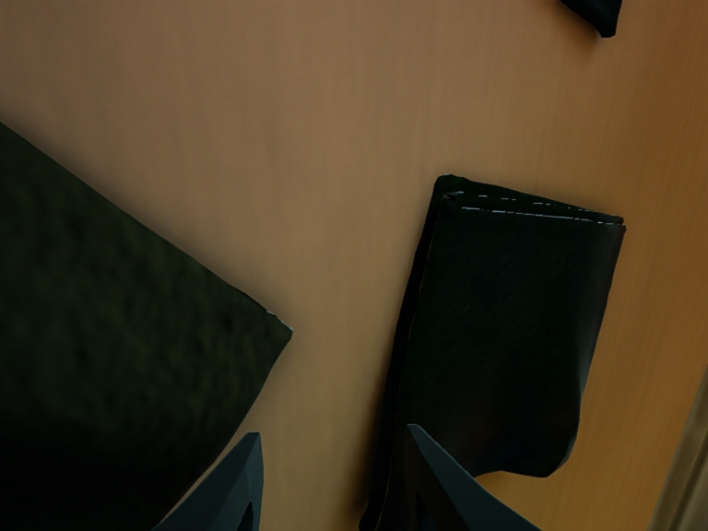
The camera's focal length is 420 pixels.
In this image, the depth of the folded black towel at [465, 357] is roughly 17.6 centimetres.
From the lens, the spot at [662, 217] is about 27.6 centimetres away.
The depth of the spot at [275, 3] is 10.4 centimetres.
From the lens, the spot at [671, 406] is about 43.8 centimetres away.
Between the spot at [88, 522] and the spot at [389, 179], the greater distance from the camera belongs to the spot at [389, 179].
